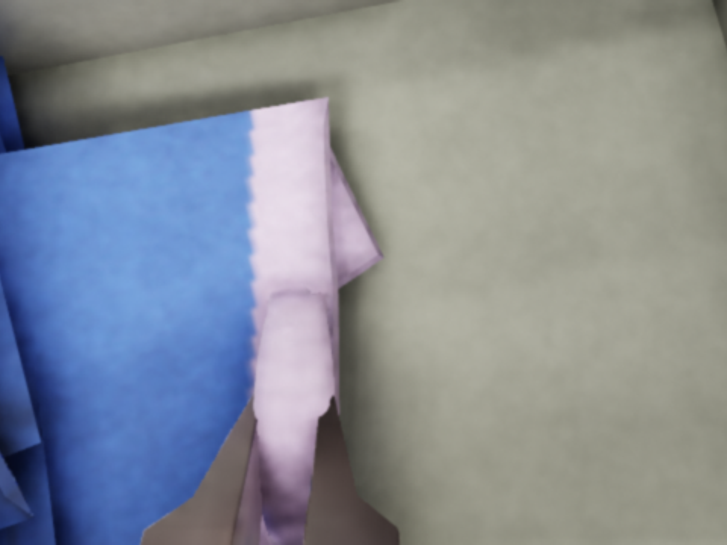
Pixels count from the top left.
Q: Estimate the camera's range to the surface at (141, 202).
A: 119 millimeters
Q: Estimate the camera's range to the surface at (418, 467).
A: 124 millimeters
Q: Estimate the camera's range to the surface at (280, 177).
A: 122 millimeters
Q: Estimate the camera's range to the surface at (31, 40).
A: 133 millimeters
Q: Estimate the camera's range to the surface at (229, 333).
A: 118 millimeters
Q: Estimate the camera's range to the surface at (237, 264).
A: 119 millimeters
